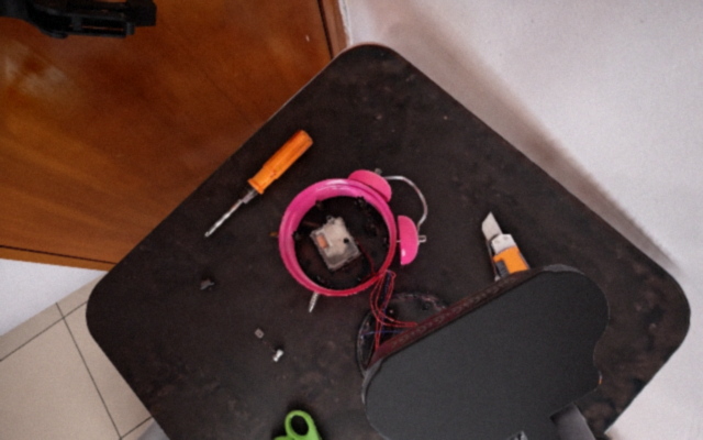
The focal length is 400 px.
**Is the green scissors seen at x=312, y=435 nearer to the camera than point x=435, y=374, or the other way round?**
Point x=435, y=374.

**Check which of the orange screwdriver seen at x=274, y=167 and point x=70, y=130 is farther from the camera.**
Point x=70, y=130.

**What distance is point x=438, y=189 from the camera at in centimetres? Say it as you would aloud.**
Forty-five centimetres.

